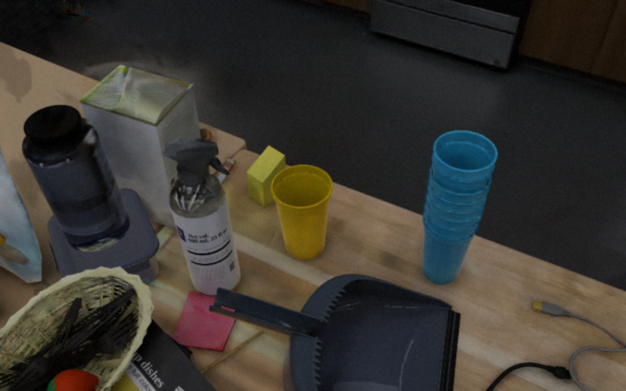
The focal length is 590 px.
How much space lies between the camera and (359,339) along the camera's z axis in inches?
30.81

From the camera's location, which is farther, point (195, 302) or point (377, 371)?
point (195, 302)

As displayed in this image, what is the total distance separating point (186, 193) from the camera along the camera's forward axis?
0.706 metres

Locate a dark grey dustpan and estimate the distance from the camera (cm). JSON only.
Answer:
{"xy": [370, 349], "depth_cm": 76.7}

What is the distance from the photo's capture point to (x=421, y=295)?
31.38 inches

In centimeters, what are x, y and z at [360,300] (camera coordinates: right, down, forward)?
(6.7, 14.7, 82.3)

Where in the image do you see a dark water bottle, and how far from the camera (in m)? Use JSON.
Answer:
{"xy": [87, 192], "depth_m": 0.743}

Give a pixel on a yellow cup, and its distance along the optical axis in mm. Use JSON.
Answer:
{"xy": [307, 230], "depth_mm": 832}

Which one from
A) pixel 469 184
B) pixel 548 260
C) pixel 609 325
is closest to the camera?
pixel 469 184

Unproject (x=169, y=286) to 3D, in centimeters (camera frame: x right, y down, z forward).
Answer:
(-21.1, 13.3, 85.9)

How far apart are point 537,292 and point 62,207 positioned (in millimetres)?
658

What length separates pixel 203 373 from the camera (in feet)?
2.492

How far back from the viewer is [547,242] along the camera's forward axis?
2147 millimetres

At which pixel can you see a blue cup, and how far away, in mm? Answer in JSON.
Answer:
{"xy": [474, 149], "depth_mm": 730}

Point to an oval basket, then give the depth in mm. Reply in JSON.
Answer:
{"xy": [74, 283], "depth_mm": 719}

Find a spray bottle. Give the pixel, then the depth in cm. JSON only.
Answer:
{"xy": [195, 217], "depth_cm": 71.5}

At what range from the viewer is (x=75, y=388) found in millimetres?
626

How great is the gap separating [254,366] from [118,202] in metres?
0.289

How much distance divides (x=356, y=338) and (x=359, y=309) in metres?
0.048

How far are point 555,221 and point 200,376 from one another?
1862 mm

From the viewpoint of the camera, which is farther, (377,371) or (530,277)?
(530,277)

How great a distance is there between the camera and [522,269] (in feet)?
2.832

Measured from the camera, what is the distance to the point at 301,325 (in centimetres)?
73.4
